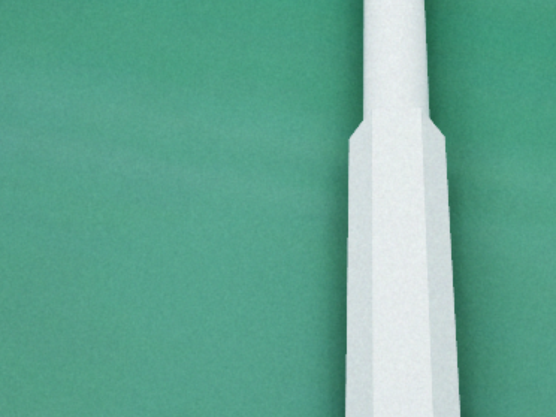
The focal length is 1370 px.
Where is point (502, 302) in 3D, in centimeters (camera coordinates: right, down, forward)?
(2.2, 0.9, 13.3)

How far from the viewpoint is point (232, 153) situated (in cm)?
15.0

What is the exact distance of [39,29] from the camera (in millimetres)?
166

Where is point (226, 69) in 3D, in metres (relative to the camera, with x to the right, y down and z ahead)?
(-0.006, -0.016, 0.158)

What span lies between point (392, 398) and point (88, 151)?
52mm

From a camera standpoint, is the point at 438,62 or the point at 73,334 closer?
the point at 73,334

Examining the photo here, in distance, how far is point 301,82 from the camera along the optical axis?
0.512 ft

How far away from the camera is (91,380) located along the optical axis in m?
0.132

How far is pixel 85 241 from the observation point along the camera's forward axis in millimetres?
143

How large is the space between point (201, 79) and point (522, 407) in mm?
56

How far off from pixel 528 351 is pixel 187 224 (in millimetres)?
38

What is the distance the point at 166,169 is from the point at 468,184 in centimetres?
3.3

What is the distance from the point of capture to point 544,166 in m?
0.145

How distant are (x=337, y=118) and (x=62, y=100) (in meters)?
0.031

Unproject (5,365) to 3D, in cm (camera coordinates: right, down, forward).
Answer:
(-2.6, 1.5, 13.4)

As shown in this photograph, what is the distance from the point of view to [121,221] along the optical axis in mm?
144

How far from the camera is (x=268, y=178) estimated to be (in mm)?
147

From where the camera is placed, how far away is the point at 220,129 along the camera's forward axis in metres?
0.152

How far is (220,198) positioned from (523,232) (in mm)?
32
